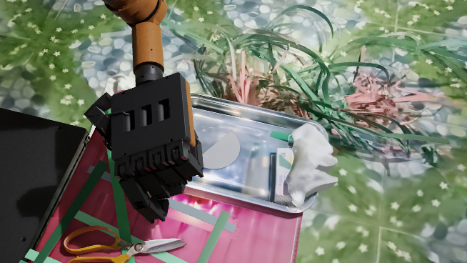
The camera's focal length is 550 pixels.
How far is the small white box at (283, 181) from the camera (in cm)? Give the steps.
Actual span: about 10.2 cm
Edge pixels: (283, 201), (284, 147)
Span in pixels = sqrt((284 - 283)^2 + (201 - 147)^2) = 54 px
Depth = focal length * actual span / span in pixels = 550 * 10.2 / 54 = 103.9 cm
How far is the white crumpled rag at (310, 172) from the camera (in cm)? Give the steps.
Actual span: about 10.4 cm
Edge pixels: (293, 143), (322, 191)
Span in pixels = sqrt((322 - 293)^2 + (191 - 143)^2) = 56 px
Depth = focal length * actual span / span in pixels = 550 * 10.4 / 56 = 102.1 cm
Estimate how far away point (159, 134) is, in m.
0.81
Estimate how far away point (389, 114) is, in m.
1.62
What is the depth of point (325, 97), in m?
1.53
